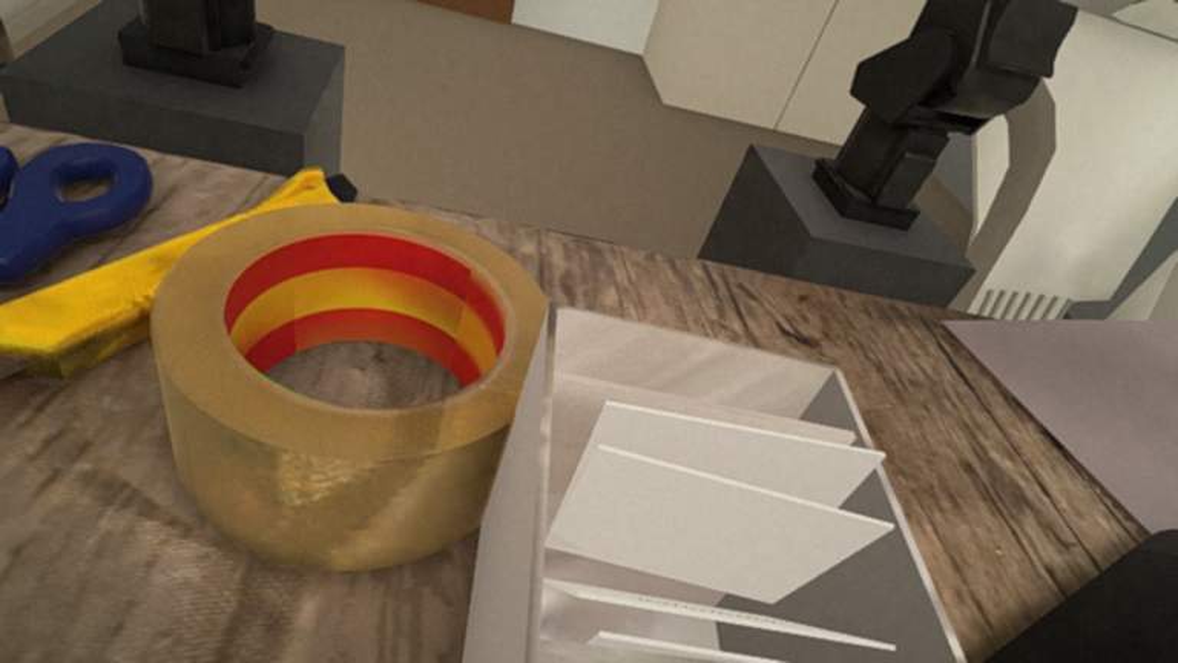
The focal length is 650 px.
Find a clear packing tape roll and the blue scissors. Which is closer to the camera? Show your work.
Clear packing tape roll: at (361, 490), depth: about 16.0 cm
Blue scissors: at (26, 221), depth: about 22.9 cm
Compare the depths: 16.0 < 22.9
Closer: clear packing tape roll
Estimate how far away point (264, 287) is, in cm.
20.5
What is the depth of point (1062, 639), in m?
0.209
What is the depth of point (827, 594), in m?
0.150
